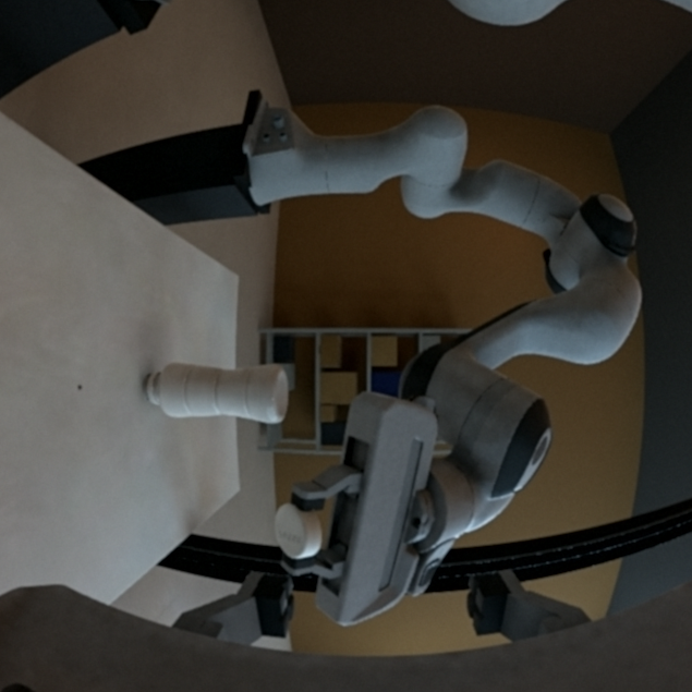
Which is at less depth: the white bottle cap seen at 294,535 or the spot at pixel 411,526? It looks like the white bottle cap seen at 294,535 is nearer.
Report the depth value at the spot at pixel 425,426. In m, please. The spot at pixel 425,426 sits about 0.27m away.
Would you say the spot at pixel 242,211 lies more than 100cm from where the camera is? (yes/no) No
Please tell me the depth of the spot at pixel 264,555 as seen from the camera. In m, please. It's 0.46m away.
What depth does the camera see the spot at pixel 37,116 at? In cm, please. Maybe 63cm.
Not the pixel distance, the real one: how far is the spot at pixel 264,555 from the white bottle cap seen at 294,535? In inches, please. Straight line: 12in.
